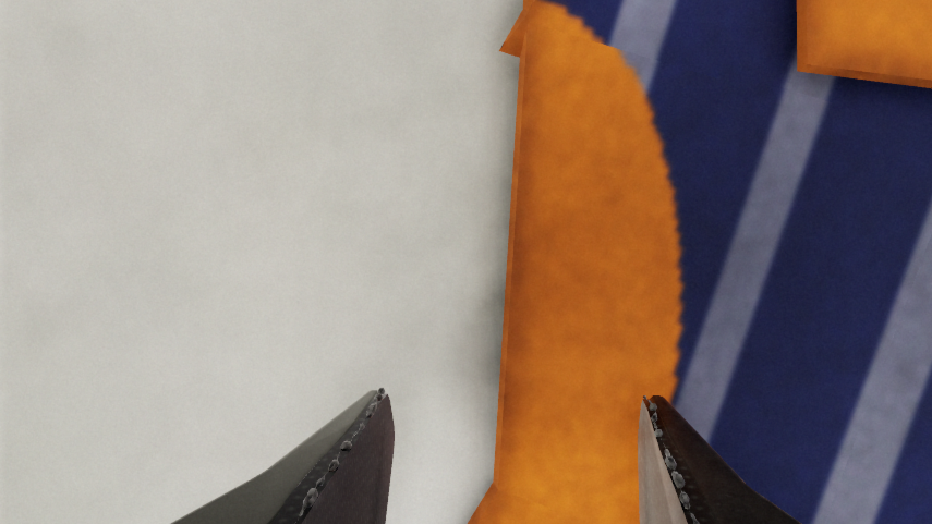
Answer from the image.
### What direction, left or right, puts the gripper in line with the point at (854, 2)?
right

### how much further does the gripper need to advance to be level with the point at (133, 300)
about 30mm

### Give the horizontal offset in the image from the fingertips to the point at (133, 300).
left 66mm

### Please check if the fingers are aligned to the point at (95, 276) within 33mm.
no

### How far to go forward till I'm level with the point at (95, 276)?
about 33mm

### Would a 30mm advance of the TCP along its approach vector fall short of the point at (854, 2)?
yes

